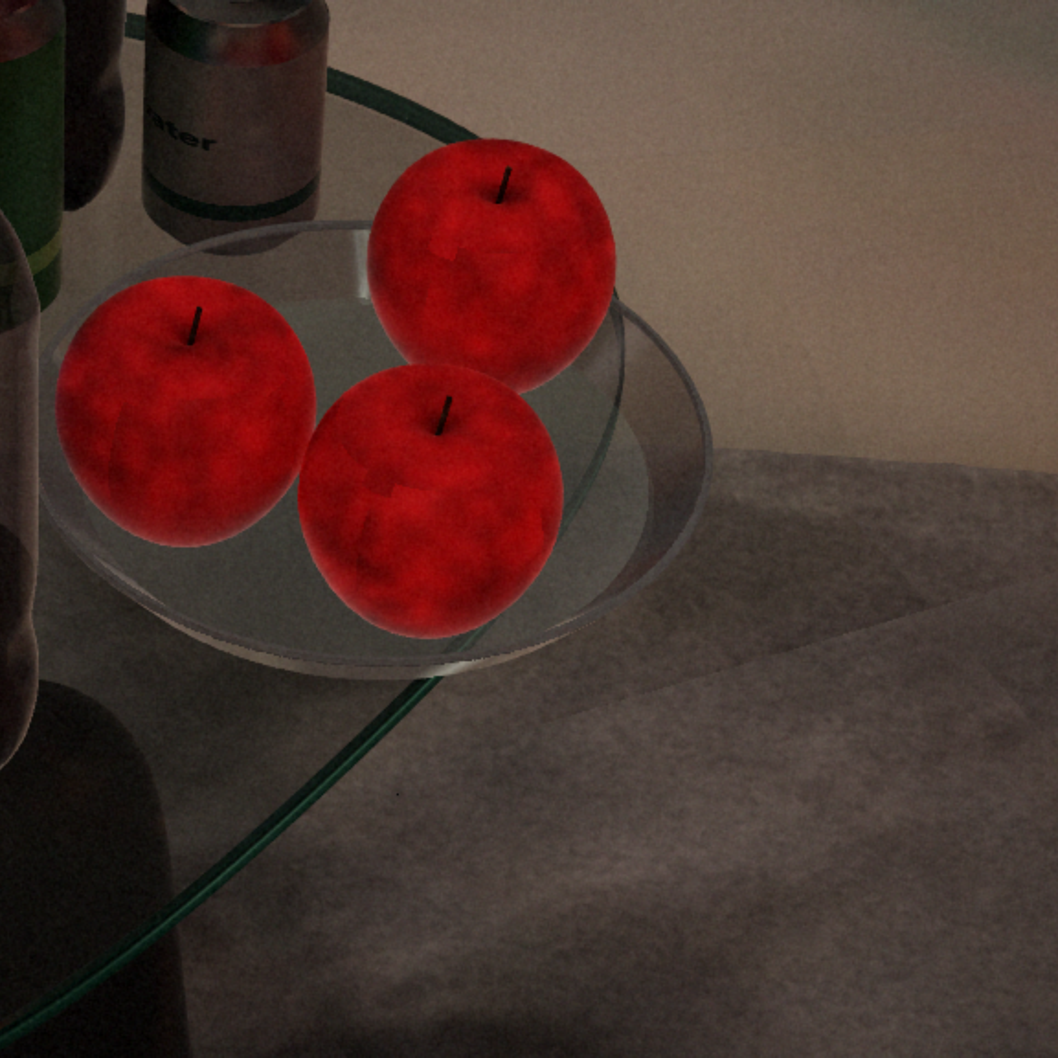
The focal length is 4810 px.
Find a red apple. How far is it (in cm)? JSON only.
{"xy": [472, 493], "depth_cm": 135.3}
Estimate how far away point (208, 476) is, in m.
1.38
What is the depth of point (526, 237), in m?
1.44
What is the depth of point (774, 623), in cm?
201.2
